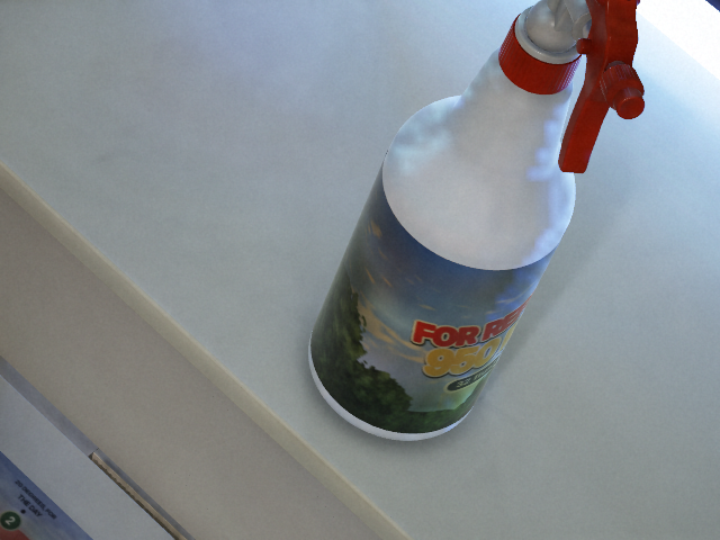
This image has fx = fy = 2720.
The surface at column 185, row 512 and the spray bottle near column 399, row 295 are 27 cm apart.
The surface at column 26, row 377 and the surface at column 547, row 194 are 40 cm apart.
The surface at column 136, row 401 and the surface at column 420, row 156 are 29 cm apart.
